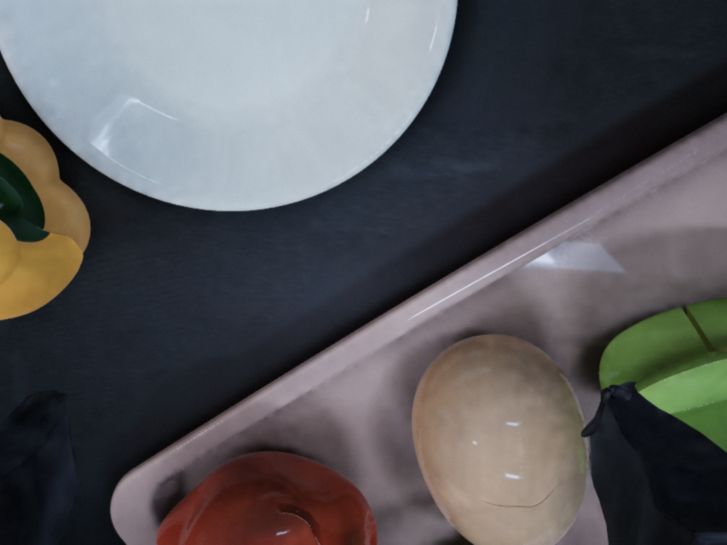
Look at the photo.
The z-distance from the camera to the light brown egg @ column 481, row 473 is 8 inches.
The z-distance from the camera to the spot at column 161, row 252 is 9 inches.
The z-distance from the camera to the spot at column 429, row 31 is 8 inches.
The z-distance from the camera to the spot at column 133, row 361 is 10 inches.
